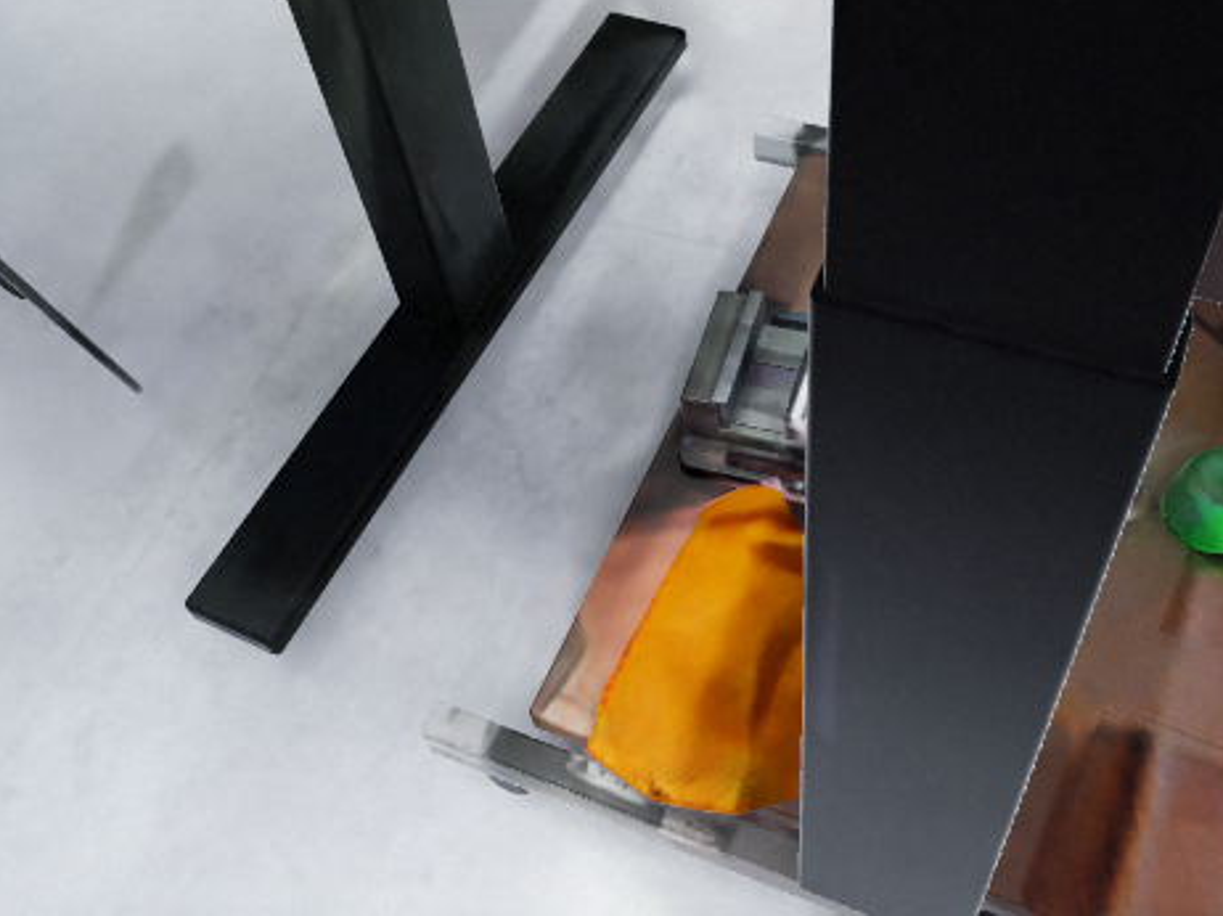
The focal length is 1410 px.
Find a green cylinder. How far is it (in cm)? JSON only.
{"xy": [1216, 509], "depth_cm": 78.0}
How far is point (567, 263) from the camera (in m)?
1.067
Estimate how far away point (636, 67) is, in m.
1.116
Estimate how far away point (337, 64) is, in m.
0.801
